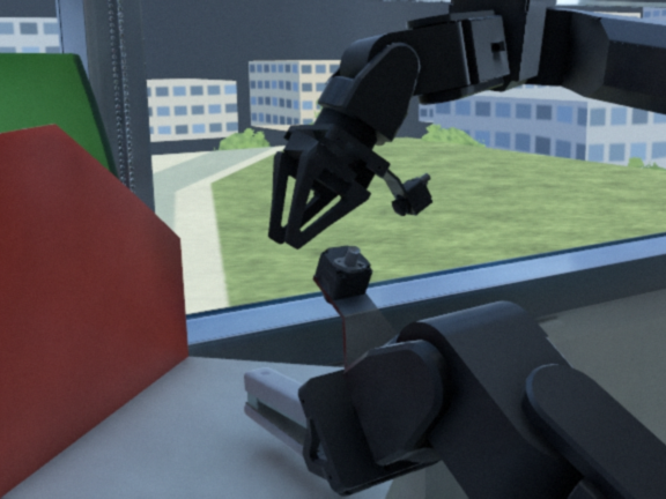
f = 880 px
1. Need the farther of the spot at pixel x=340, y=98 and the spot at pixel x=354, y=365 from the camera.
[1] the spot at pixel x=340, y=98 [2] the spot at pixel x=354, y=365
[1]
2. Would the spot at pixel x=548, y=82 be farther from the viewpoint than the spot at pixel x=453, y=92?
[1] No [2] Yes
[2]
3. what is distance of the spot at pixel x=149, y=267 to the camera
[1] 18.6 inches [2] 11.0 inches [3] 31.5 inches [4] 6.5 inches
[3]
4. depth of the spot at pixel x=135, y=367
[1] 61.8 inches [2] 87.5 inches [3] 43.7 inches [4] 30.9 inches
[4]
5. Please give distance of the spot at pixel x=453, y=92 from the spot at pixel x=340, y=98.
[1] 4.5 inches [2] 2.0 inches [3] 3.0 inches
[1]
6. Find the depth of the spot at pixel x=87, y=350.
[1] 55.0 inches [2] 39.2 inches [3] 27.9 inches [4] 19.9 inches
[3]
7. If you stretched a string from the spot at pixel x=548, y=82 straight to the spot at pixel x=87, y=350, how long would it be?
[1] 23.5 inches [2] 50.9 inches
[1]
